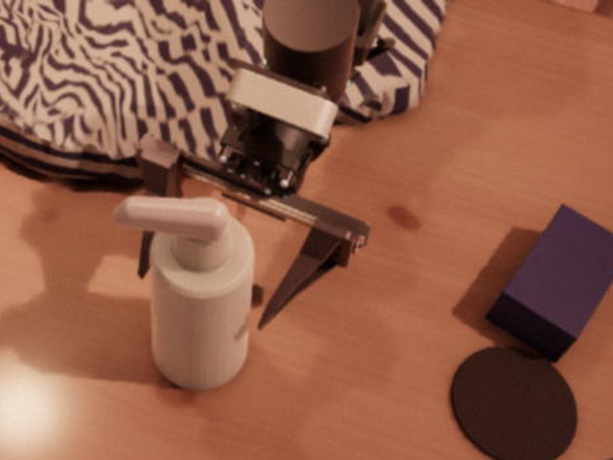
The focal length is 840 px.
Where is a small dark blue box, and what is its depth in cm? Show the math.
Pixel: (538, 316)
Endpoints: (522, 342), (598, 224)
Size in the image = sqrt((598 - 522)^2 + (342 - 224)^2) = 140 px
Physical size: about 11.1 cm
Distance from the camera = focal length * physical size / size in the image = 840 * 11.1 / 140 = 66.6 cm
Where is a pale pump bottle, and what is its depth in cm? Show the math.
Pixel: (187, 333)
Endpoints: (150, 302), (250, 302)
Size in the image = 250 - 150 = 100 px
Physical size: about 6.5 cm
Distance from the camera = focal length * physical size / size in the image = 840 * 6.5 / 100 = 54.6 cm
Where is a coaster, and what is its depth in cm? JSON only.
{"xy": [492, 381], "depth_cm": 62.8}
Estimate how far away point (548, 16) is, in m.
0.848
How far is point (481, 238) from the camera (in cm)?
70.1
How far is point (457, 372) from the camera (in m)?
0.631
